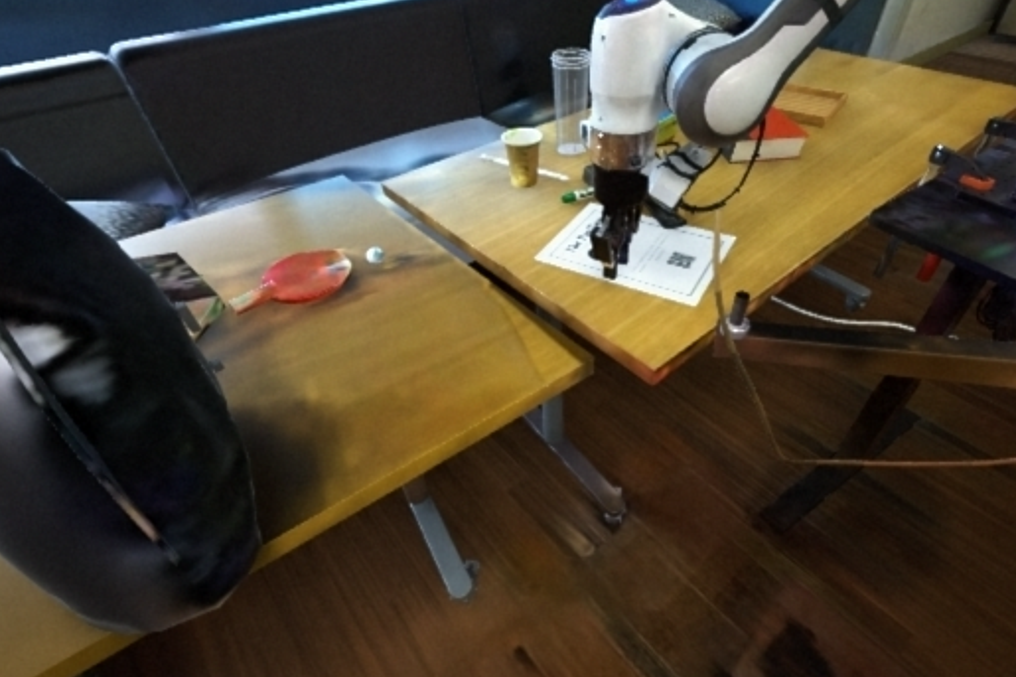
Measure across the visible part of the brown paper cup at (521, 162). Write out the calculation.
Actual span ≈ 11.6 cm
Opposite edges: (521, 128), (521, 187)
Span in pixels = 187 - 128 = 59 px
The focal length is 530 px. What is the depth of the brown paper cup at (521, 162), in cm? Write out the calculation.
Distance from the camera = focal length · actual span / span in pixels = 530 · 11.6 / 59 = 104.2 cm
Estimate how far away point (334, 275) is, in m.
0.835
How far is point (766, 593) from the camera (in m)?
1.208
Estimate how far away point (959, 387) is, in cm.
164.6
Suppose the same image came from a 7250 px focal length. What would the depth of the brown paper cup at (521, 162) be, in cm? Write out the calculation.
Distance from the camera = focal length · actual span / span in pixels = 7250 · 11.6 / 59 = 1425.4 cm
